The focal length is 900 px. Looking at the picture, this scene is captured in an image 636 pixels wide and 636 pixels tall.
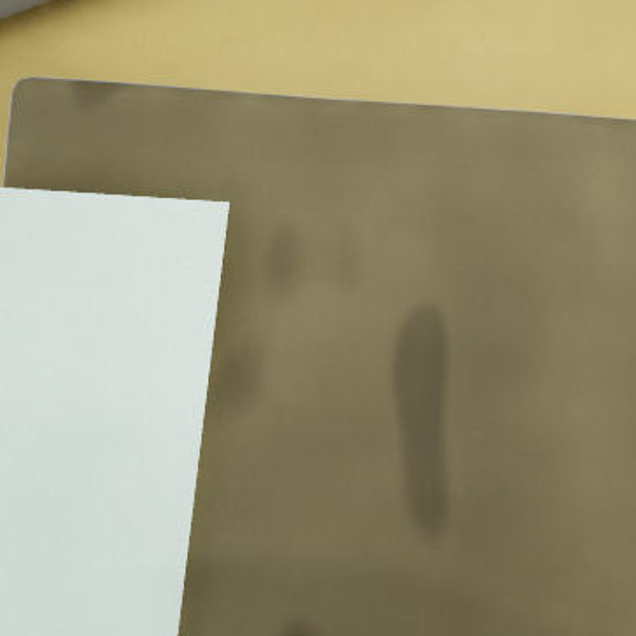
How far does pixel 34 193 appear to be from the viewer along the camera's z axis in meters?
0.083

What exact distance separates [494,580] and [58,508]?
3.9 cm

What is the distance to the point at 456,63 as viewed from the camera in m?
0.163

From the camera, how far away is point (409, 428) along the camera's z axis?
0.083 meters

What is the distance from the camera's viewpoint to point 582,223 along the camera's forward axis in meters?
0.085

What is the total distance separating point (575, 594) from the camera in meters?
0.081

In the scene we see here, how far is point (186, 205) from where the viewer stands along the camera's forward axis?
0.083 meters

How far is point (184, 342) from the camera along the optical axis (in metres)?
0.081

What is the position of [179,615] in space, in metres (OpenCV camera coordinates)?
(-0.012, 0.026, 0.079)

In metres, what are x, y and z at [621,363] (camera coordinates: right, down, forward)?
(0.028, 0.004, 0.084)

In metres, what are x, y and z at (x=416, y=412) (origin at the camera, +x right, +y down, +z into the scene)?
(0.009, 0.009, 0.083)

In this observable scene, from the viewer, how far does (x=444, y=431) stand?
8.3 centimetres

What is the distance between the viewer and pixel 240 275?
84 mm
